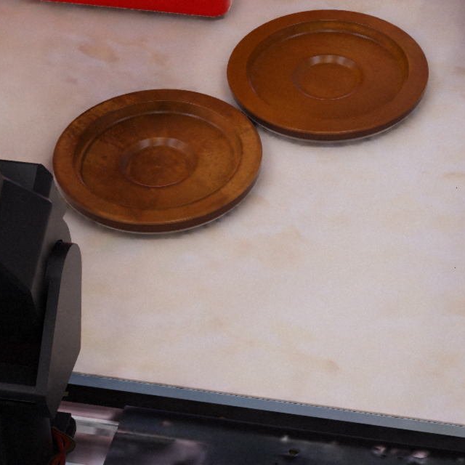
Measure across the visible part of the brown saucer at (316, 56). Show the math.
Actual span ≈ 11.2 cm
Edges: (226, 76), (428, 76)
Apparent span = 428 − 226 = 202 px
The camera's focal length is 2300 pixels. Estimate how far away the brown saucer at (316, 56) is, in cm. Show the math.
Distance from the camera = focal length × actual span ÷ apparent span = 2300 × 11.2 ÷ 202 = 127.5 cm
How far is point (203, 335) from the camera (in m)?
1.149
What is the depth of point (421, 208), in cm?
121.7
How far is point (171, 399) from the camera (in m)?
1.152
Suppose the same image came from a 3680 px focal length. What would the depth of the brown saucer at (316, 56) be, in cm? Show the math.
Distance from the camera = focal length × actual span ÷ apparent span = 3680 × 11.2 ÷ 202 = 204.0 cm
